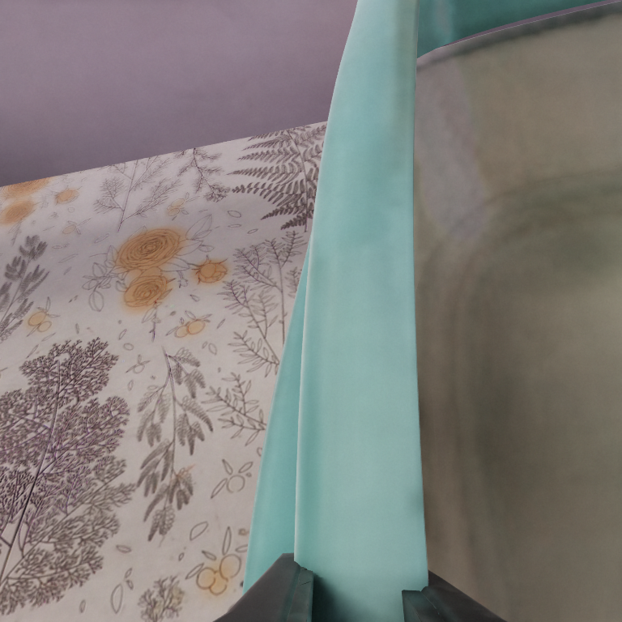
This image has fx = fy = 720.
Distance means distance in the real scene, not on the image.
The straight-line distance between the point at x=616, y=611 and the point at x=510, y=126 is 22.3cm.
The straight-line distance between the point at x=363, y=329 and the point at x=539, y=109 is 27.5cm.
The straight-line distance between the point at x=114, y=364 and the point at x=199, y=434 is 7.7cm.
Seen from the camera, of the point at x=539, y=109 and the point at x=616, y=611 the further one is the point at x=539, y=109.
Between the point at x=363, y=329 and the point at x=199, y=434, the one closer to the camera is the point at x=363, y=329.
